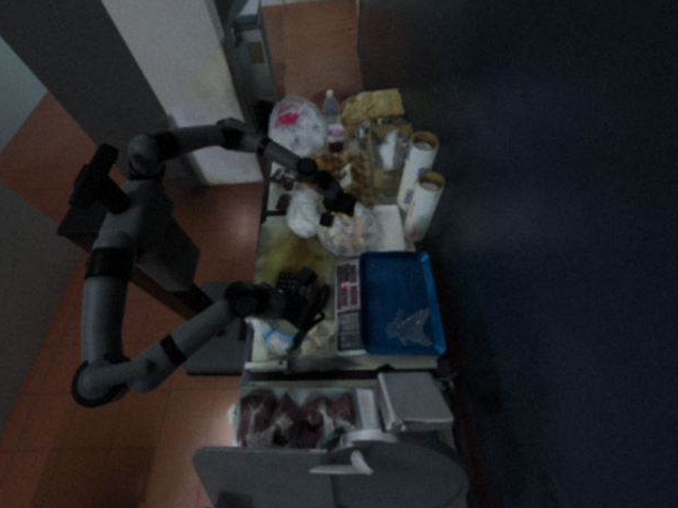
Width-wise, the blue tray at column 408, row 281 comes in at 9.3 inches.
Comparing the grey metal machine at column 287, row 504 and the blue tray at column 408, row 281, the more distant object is the blue tray.
